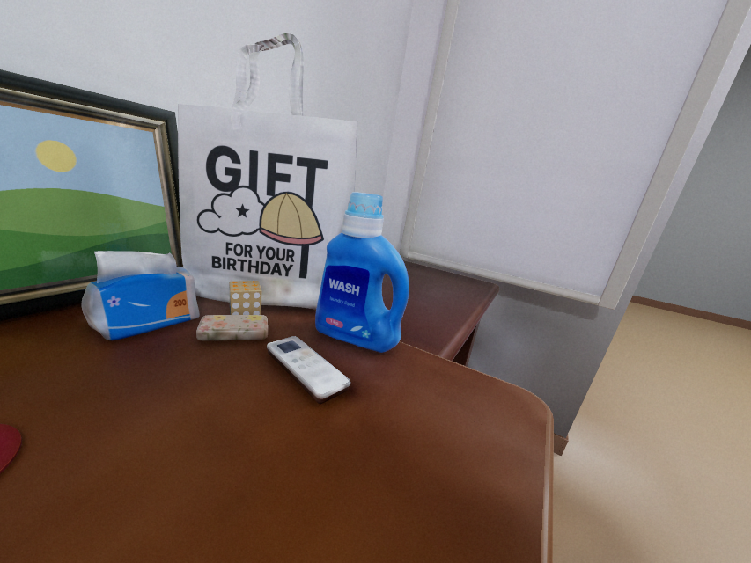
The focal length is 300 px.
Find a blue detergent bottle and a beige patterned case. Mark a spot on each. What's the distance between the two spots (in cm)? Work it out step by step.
Blue detergent bottle: pixel (364, 305), depth ≈ 46.4 cm
Beige patterned case: pixel (219, 329), depth ≈ 45.9 cm
Offset across the image ≈ 22.6 cm
Depth offset = 46.4 - 45.9 = 0.5 cm
Distance = √(offset across the image² + depth offset²) = √(22.6² + 0.5²) = 22.6 cm
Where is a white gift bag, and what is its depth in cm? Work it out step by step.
Pixel: (276, 234)
Edge pixels: (178, 165), (355, 173)
Size in pixels = √((355 - 178)² + (173 - 165)²) = 177 px
Real size ≈ 31.2 cm
Distance from the camera = focal length × real size / size in pixels = 300 × 31.2 / 177 = 52.9 cm
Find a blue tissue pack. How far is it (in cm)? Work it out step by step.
Pixel: (145, 307)
Edge pixels: (140, 251), (140, 334)
Size in pixels = 334 - 251 = 83 px
Real size ≈ 12.9 cm
Distance from the camera = focal length × real size / size in pixels = 300 × 12.9 / 83 = 46.6 cm
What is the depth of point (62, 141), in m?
0.490
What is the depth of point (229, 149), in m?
0.524
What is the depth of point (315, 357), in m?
0.423
